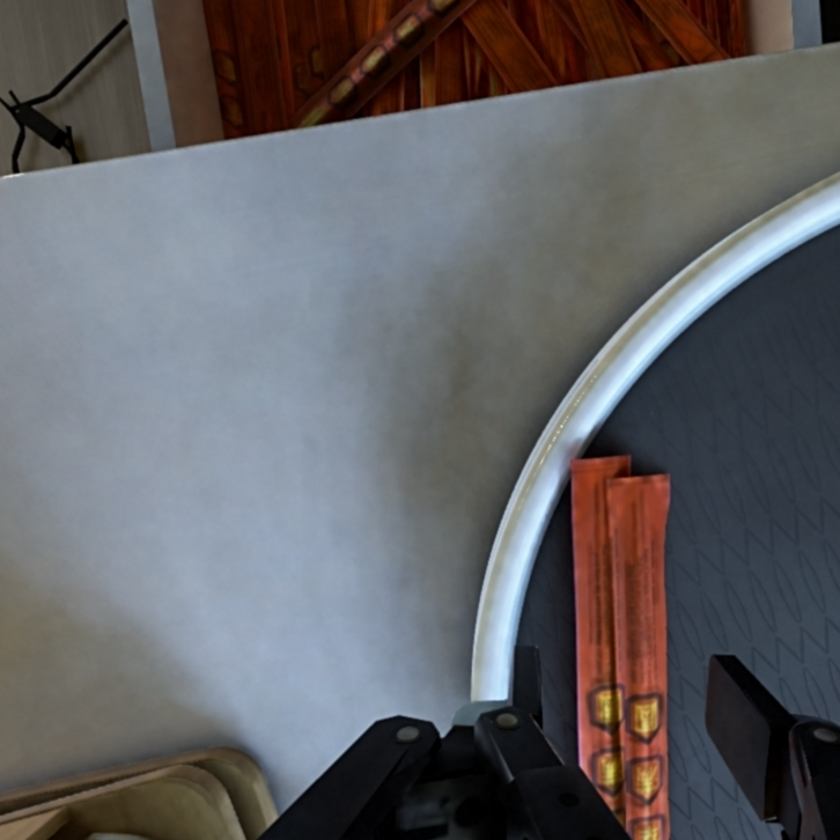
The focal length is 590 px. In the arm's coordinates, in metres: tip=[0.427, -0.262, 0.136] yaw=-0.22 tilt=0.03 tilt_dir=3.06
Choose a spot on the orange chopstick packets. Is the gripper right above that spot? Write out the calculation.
Orange chopstick packets: at (649, 739)
Going straight down, the gripper lands at: (591, 604)
Offset right in the picture ~ 0.027 m
Offset up in the picture ~ -0.055 m
Picture right, in the arm's axes = (cos(yaw), sin(yaw)) = (cos(-0.22), sin(-0.22)) = (0.976, -0.218)
Picture up, in the arm's axes = (-sin(yaw), cos(yaw)) = (0.218, 0.976)
Move = offset right * picture right + offset up * picture up = 0.027 * (0.976, -0.218) + (-0.055) * (0.218, 0.976) = (0.014, -0.060) m
New position = tip + move = (0.427, -0.262) + (0.014, -0.060) = (0.441, -0.322) m
Length of the move = sqrt(0.014**2 + (-0.060)**2) = 0.062 m
Lined up (within 0.02 m)? 0.062 >= 0.02, so no
